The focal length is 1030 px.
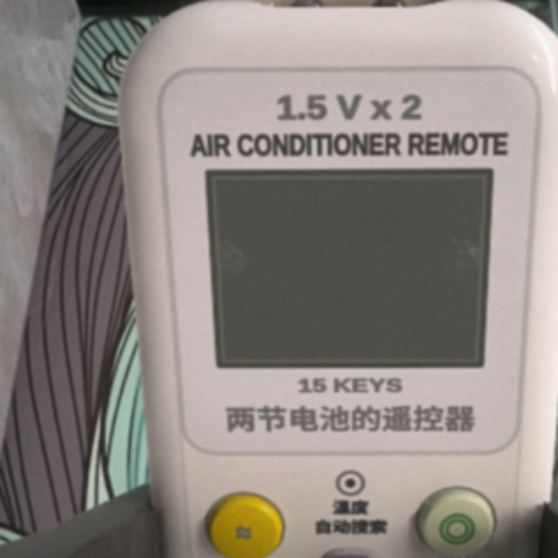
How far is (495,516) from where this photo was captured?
0.120m

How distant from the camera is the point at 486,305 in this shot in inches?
4.39

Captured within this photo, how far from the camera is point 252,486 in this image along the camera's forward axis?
121 millimetres

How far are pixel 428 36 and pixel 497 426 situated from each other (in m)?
0.044

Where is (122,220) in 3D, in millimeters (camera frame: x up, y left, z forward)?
(43, 116, 775)

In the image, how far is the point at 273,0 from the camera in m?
0.112

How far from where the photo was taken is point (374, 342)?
0.374ft

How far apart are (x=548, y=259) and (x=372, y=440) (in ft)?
0.095

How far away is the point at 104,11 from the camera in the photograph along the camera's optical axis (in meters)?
0.867

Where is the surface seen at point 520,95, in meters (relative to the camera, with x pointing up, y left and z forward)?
(0.019, -0.024, 0.104)

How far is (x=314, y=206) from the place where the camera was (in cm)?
10.9

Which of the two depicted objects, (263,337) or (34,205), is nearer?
(263,337)

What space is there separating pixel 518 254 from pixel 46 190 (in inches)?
26.34

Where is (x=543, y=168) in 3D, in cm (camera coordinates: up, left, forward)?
(1.2, -2.7, 10.6)

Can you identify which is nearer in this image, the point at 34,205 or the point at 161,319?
the point at 161,319

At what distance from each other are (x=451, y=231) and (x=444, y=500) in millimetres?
32

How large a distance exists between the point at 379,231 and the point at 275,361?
0.019 metres

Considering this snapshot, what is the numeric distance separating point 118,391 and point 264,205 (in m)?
0.611

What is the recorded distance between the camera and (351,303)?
0.369 feet

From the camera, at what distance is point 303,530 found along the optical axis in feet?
0.402
